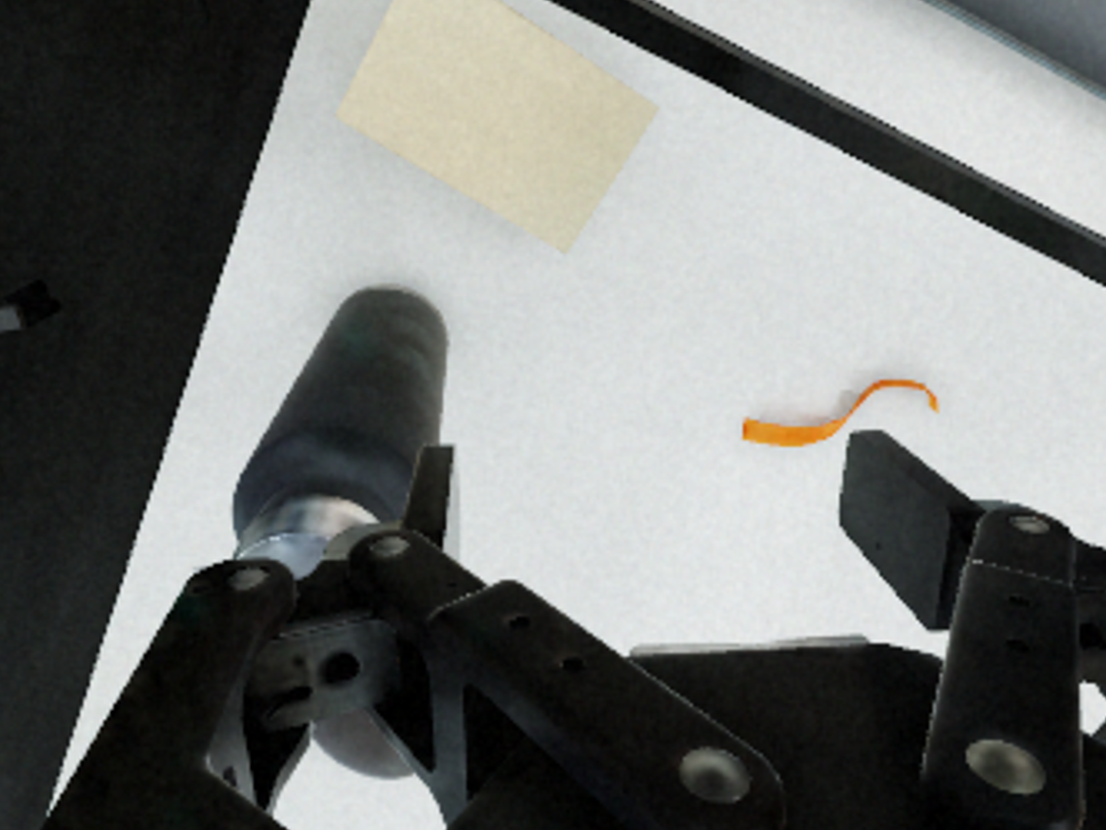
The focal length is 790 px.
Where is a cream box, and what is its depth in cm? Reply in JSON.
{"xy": [548, 108], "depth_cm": 39.0}
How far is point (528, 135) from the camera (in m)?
0.394
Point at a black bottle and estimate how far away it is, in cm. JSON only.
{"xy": [354, 431], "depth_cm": 27.7}
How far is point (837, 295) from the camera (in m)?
0.501
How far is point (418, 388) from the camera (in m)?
0.345
